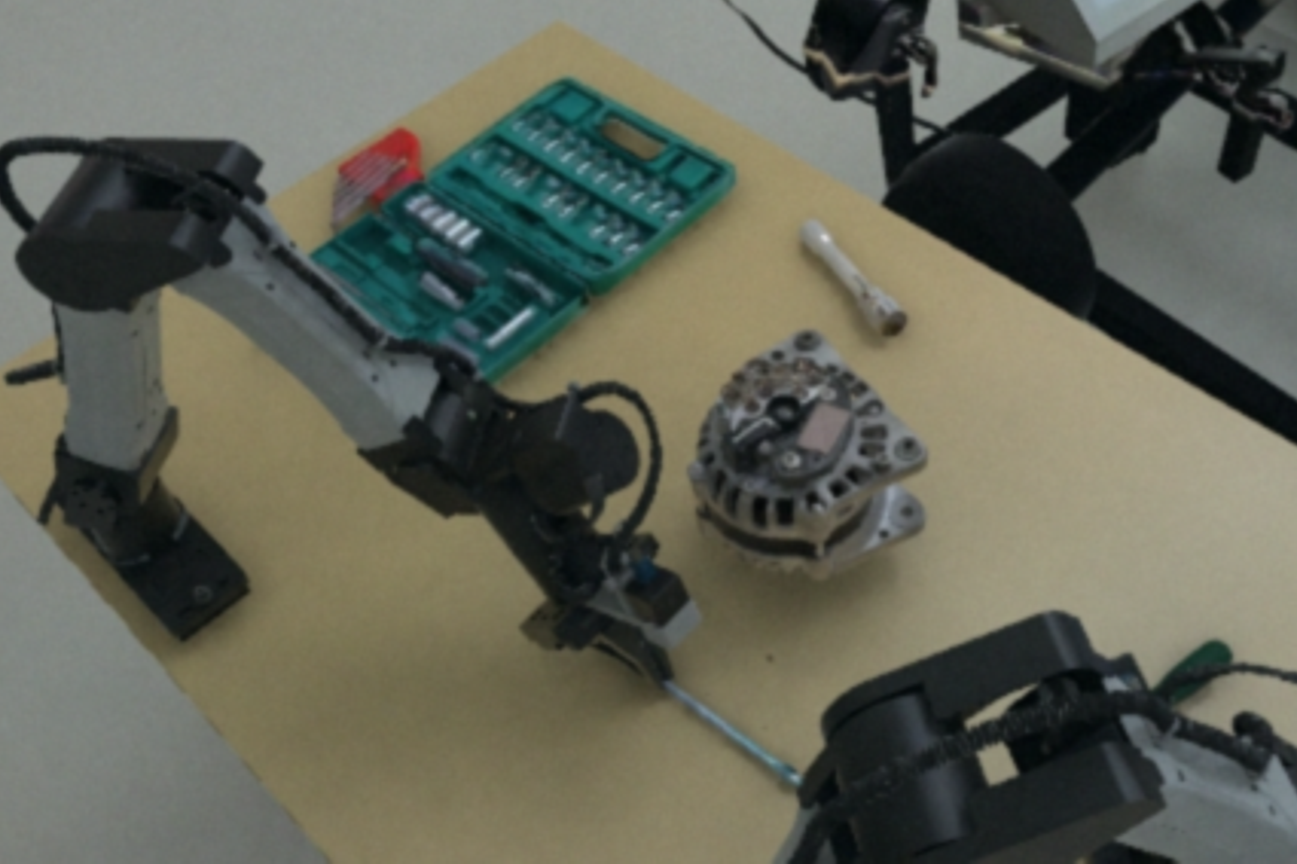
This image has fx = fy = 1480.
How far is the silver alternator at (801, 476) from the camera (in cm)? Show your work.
Real size ≈ 16.9 cm
Edges: (720, 392), (875, 553)
Size in pixels = sqrt((875 - 720)^2 + (553 - 392)^2) = 223 px
Distance = focal length * real size / size in pixels = 1480 * 16.9 / 223 = 112.2 cm
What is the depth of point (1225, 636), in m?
1.09
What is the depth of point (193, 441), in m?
1.28
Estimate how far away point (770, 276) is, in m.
1.37
